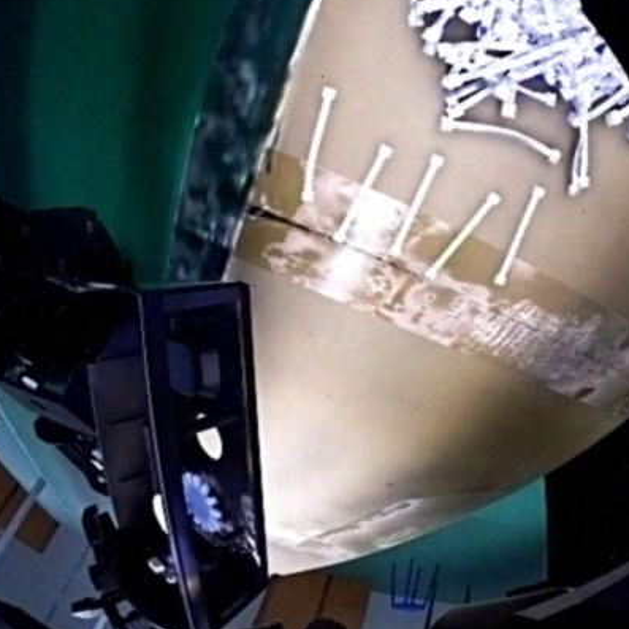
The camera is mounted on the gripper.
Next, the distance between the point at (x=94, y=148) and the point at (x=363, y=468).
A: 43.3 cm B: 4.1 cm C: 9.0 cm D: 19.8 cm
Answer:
A
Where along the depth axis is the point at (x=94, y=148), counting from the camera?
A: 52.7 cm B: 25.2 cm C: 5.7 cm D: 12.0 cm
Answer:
B
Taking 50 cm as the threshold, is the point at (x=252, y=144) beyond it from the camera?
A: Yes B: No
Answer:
B
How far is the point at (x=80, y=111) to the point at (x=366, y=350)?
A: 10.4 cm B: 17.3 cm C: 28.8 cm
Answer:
C
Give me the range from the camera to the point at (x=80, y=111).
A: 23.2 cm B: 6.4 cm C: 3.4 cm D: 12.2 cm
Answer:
A
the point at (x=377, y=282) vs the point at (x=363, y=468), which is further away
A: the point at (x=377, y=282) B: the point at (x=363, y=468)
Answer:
B
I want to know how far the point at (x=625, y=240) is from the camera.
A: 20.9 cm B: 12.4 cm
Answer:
A
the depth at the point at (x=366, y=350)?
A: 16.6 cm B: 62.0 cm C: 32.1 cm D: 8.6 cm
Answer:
C
